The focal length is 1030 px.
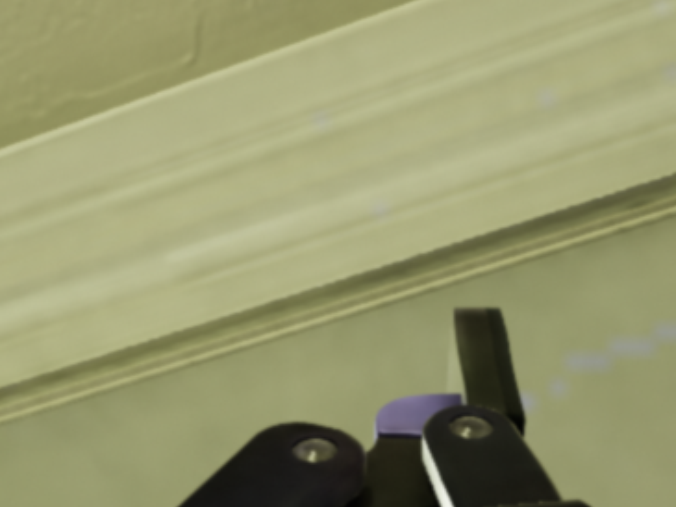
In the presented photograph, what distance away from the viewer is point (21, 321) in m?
0.305

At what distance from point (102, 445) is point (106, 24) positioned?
12.4cm

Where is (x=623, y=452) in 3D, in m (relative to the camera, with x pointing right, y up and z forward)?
(0.079, -0.055, 0.282)

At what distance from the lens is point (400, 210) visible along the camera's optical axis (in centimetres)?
28.0

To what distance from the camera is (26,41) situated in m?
0.309

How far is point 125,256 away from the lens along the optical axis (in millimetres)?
299

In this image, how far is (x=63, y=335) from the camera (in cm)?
30.5

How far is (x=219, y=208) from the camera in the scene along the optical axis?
11.48 inches

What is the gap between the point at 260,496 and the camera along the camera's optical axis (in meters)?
0.108

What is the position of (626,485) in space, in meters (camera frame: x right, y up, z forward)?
(0.080, -0.064, 0.282)

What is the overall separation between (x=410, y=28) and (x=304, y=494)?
7.21 inches

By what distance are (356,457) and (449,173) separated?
16.9cm

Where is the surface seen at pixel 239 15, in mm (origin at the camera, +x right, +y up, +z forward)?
(-28, 68, 295)

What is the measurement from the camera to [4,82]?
1.021 feet

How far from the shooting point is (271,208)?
28.9 cm

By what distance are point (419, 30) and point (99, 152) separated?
95 millimetres

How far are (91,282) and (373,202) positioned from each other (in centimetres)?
8.5
